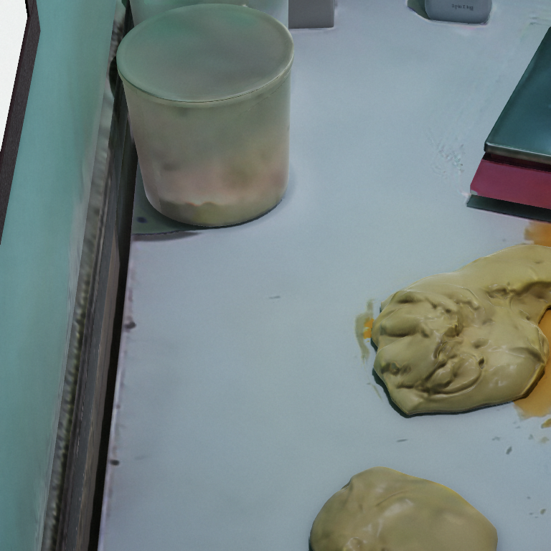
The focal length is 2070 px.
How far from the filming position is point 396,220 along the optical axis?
303.5cm

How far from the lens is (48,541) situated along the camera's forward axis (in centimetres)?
226.8

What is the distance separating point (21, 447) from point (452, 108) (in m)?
1.311

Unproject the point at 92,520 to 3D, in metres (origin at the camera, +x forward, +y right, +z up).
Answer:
(2.672, -0.237, -0.317)

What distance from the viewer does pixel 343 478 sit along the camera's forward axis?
2.618 m

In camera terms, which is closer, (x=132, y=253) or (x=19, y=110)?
(x=19, y=110)

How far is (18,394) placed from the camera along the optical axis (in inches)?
84.19

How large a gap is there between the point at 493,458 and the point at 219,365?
0.408m

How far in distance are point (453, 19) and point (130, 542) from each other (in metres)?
1.266

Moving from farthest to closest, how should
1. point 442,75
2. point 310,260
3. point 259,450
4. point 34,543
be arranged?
point 442,75 > point 310,260 > point 259,450 > point 34,543

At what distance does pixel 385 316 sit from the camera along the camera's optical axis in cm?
280.9

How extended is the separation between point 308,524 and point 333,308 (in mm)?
420

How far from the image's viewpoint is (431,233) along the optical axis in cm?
300.6

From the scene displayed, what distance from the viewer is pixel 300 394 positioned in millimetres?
2748

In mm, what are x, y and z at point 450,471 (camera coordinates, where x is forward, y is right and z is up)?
(2619, 222, -248)

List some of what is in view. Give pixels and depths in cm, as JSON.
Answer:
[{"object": "large rough dough mass", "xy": [477, 344], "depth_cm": 274.2}, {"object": "whitish container", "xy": [251, 154], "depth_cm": 297.0}]

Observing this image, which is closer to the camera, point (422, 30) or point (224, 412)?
point (224, 412)

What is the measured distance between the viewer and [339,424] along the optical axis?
2.697m
